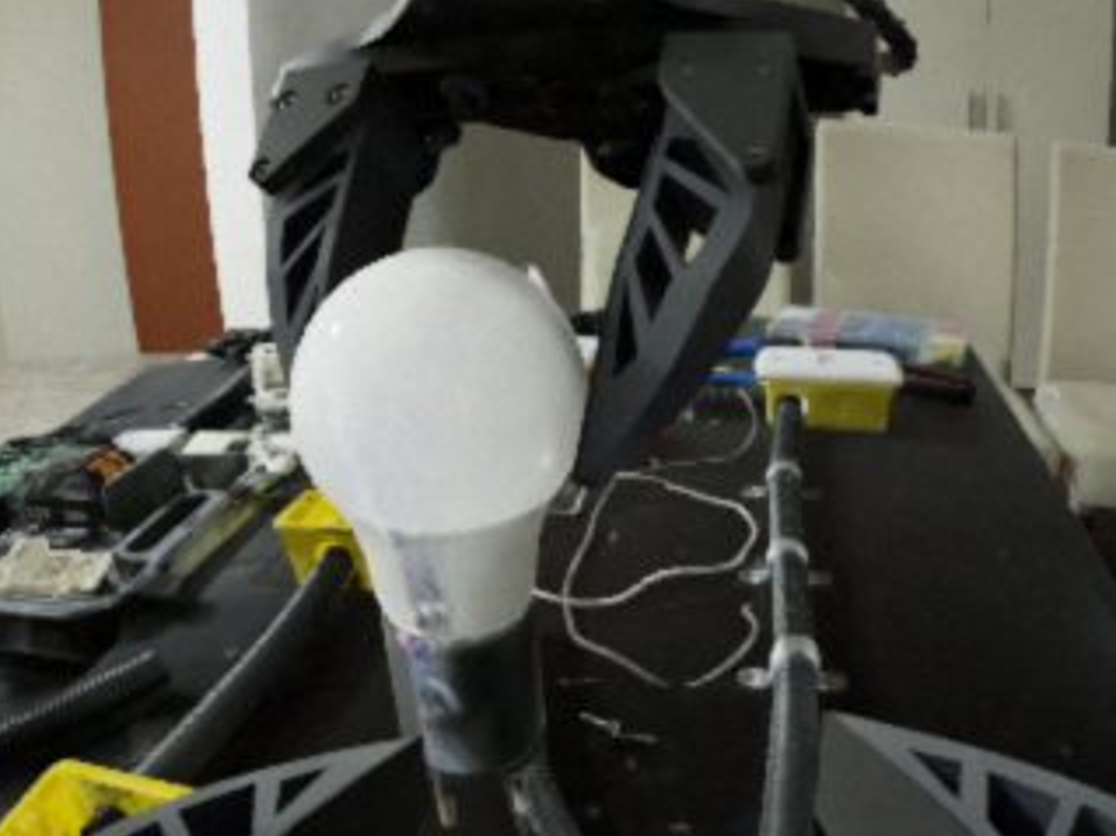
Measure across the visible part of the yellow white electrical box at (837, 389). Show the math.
Real span ~ 10.0 cm
Endpoints: (766, 385), (891, 392)
Span in the image = sqrt((891 - 766)**2 + (392 - 385)**2) = 125 px
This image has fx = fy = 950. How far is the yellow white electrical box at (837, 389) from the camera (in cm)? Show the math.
Depth = focal length * real span / span in the image = 950 * 10.0 / 125 = 76.0 cm
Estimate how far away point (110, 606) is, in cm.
48.1
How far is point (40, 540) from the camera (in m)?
0.531
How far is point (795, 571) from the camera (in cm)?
50.2
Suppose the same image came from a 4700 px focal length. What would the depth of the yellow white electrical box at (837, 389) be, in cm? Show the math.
Depth = focal length * real span / span in the image = 4700 * 10.0 / 125 = 376.0 cm
